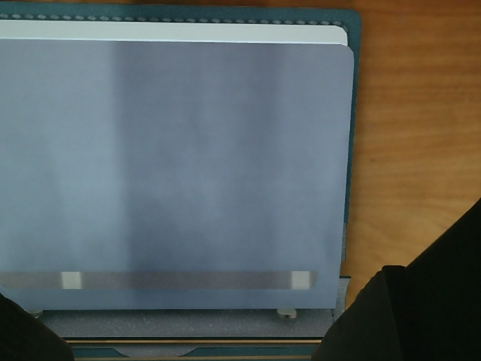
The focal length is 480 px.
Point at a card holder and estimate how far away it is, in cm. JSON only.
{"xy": [38, 105], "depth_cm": 11.9}
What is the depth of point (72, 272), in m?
0.129
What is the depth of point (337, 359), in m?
0.075
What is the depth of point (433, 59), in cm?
13.1
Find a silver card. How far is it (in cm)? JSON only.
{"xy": [261, 280], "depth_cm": 13.1}
